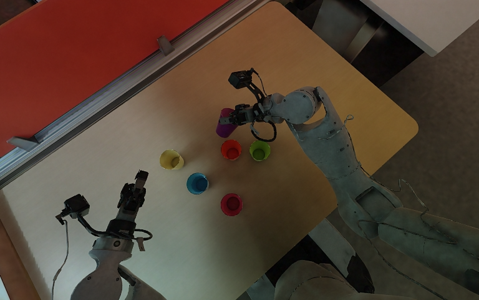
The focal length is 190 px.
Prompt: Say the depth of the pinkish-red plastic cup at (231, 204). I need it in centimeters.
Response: About 70.5 cm.

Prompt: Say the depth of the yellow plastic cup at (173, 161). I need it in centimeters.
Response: About 75.2 cm.

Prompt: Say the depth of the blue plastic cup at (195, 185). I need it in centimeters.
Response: About 68.7 cm.

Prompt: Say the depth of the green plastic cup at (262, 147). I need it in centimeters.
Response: About 73.1 cm.

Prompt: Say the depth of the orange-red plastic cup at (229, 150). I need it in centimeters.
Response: About 75.3 cm.

